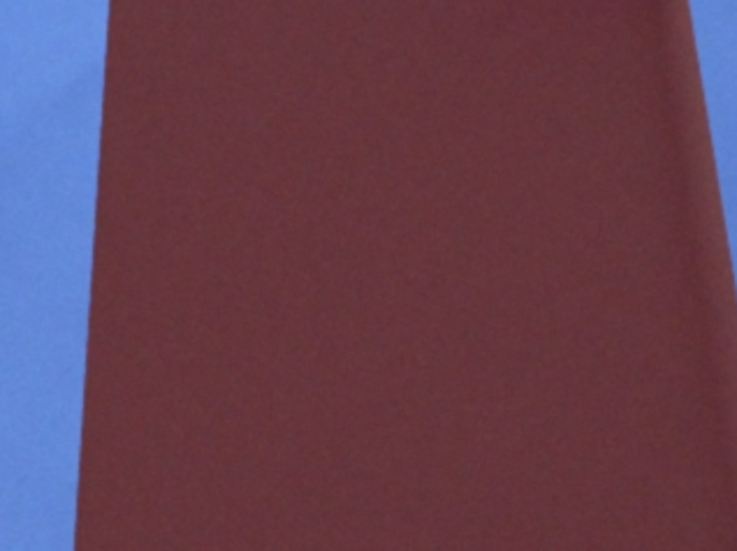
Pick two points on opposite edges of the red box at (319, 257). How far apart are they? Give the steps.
Physical span ≈ 9.0 cm
Edges: (93, 243), (736, 285)
Span in the image = √((736 − 93)² + (285 − 243)²) = 644 px
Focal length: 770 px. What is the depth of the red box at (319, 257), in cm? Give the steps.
Distance from the camera = focal length × physical span ÷ span in the image = 770 × 9.0 ÷ 644 = 10.8 cm
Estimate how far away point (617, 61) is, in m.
0.101
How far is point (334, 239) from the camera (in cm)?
10.5
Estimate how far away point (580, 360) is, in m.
0.093
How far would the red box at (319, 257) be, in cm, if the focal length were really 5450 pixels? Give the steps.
Distance from the camera = focal length × physical span ÷ span in the image = 5450 × 9.0 ÷ 644 = 76.2 cm
